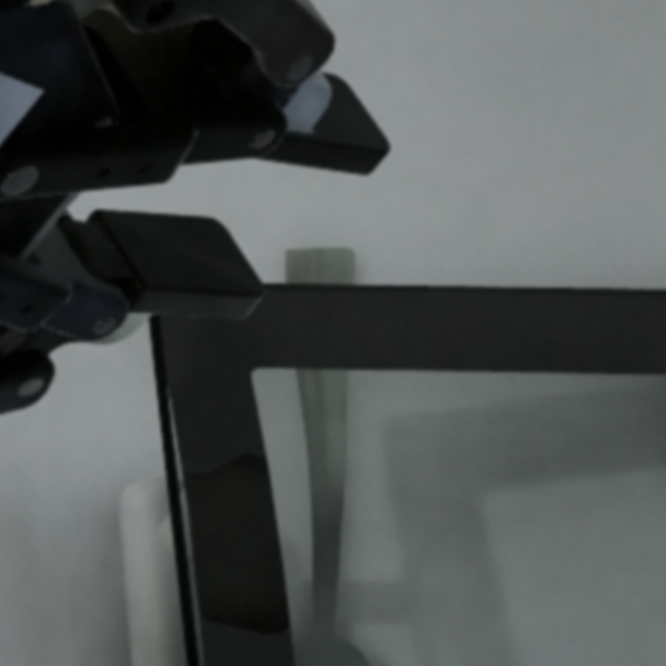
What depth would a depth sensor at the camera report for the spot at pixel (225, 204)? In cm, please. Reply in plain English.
The camera's distance to the spot at pixel (225, 204) comes out to 95.3 cm.
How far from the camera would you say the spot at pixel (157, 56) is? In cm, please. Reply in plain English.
The depth of the spot at pixel (157, 56) is 60.4 cm.
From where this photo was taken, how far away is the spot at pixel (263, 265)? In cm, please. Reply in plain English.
The spot at pixel (263, 265) is at a depth of 94.1 cm.
